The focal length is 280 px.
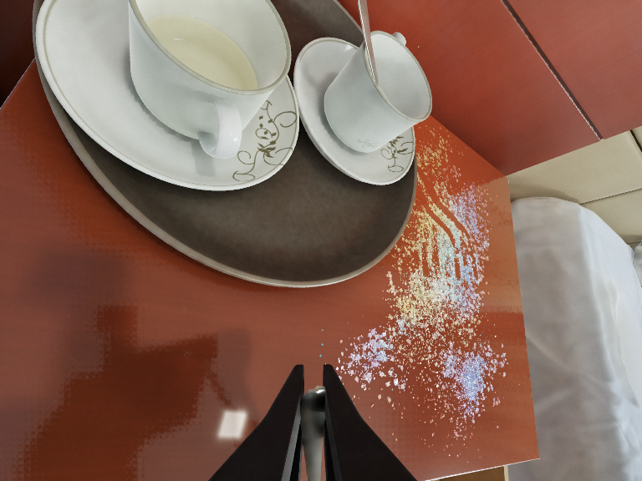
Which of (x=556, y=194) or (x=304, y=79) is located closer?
(x=304, y=79)

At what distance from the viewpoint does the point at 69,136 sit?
0.411 feet

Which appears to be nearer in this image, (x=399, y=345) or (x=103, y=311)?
(x=103, y=311)

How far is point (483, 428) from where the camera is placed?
0.928 feet

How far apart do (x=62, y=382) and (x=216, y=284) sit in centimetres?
7.8

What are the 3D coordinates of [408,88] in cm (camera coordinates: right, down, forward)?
(7.4, -12.9, 23.7)

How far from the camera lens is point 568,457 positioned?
45.9cm

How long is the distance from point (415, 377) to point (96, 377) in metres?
0.228

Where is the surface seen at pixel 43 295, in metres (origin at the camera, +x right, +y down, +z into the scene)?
(-0.127, 0.025, 0.127)

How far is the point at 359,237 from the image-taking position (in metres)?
0.237

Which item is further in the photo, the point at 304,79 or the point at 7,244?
the point at 304,79

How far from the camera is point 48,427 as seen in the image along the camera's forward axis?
0.119 meters

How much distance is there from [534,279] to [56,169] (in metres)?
0.726

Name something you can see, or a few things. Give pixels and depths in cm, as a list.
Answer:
- white cup (363, 100): 19.7 cm
- silver spoon (308, 412): 8.2 cm

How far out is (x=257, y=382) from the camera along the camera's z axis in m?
0.171

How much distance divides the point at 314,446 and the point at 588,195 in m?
0.788

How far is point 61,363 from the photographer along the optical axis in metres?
0.125

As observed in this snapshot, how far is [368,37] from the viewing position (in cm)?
18.1
